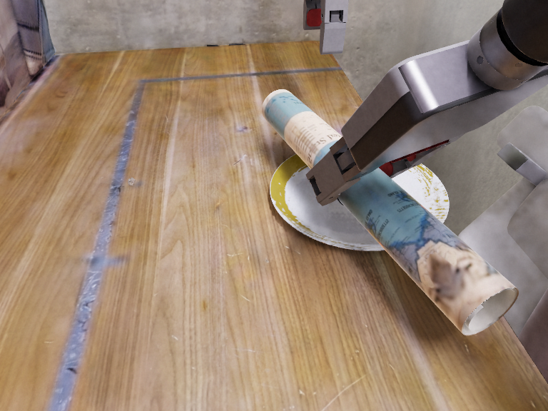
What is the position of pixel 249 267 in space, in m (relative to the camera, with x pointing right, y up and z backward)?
(-0.031, -0.078, -0.526)

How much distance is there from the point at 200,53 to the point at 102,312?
84.2 cm

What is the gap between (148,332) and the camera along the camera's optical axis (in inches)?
17.86

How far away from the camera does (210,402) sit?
39.5 centimetres

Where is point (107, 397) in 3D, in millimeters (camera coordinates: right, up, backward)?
(-159, -183, -399)

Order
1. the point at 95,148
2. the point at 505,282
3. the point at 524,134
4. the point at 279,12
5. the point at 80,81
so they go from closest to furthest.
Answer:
1. the point at 505,282
2. the point at 95,148
3. the point at 524,134
4. the point at 80,81
5. the point at 279,12

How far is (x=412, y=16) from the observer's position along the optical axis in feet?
3.896

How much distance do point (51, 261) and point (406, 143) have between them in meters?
0.459

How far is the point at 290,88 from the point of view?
0.942 metres

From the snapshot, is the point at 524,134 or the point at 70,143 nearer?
the point at 70,143

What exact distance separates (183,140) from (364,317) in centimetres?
47.2

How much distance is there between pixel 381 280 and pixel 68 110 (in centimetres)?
72.5

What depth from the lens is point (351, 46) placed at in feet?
4.013

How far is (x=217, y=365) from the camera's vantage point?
42.3 centimetres

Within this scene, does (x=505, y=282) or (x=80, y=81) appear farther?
(x=80, y=81)

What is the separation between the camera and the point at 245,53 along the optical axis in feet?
3.685

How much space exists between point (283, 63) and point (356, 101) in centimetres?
26.7

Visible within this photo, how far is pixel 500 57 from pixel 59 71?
1.055 metres

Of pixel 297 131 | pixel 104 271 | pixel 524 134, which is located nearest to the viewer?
pixel 104 271

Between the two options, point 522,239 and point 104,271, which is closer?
point 104,271

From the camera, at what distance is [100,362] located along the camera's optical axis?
0.427m

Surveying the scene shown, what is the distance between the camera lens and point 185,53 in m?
1.128

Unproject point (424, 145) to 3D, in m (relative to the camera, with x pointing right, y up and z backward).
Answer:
(0.133, 0.053, -0.370)
